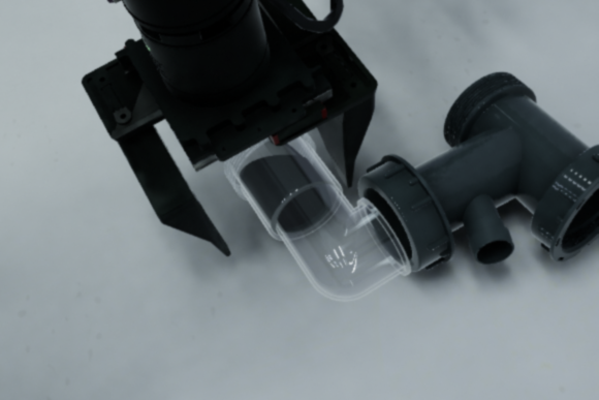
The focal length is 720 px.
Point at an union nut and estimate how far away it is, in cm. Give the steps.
Position in the image: (398, 190)
Endpoints: (375, 164), (444, 262)
Apparent span = √((444 − 375)² + (262 − 164)²) = 120 px
Physical span ≈ 6.7 cm
Depth = focal length × physical span ÷ apparent span = 720 × 6.7 ÷ 120 = 40.2 cm
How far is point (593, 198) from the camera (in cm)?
41.4
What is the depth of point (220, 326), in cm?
41.7
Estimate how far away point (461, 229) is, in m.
0.435
